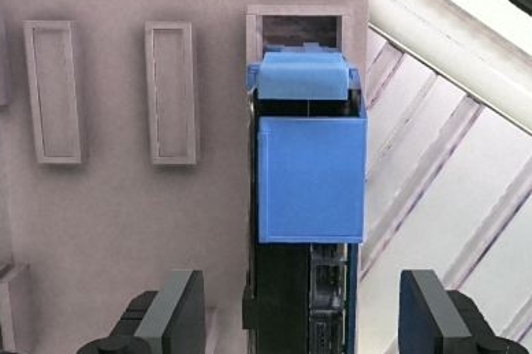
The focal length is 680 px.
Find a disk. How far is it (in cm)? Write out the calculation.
Location: (298, 278)
Opposite edges: (246, 252), (358, 255)
Span in pixels = √((358 - 246)² + (255 - 252)²) = 112 px
Real span ≈ 2.6 cm
Depth = focal length × real span / span in pixels = 680 × 2.6 / 112 = 15.8 cm
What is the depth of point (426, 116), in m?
0.294
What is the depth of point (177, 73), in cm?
27.5
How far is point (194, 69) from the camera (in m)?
0.278
